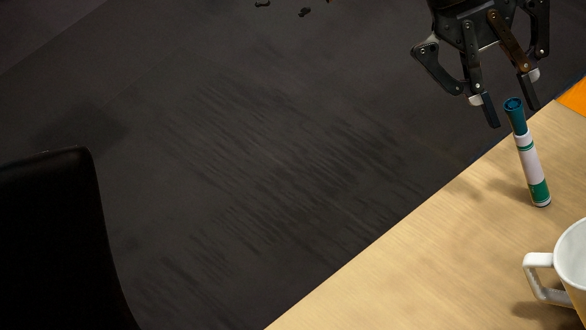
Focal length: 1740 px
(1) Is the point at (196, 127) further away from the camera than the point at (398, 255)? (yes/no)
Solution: Yes.
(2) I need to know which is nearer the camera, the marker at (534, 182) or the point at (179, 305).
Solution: The marker at (534, 182).
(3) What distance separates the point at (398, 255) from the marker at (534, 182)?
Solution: Roughly 0.5 feet.
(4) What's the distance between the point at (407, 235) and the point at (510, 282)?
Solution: Roughly 0.4 feet.
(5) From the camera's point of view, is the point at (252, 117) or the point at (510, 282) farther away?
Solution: The point at (252, 117).
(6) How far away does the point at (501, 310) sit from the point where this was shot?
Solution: Roughly 5.3 feet.
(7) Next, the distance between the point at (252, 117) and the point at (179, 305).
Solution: Roughly 1.4 feet.
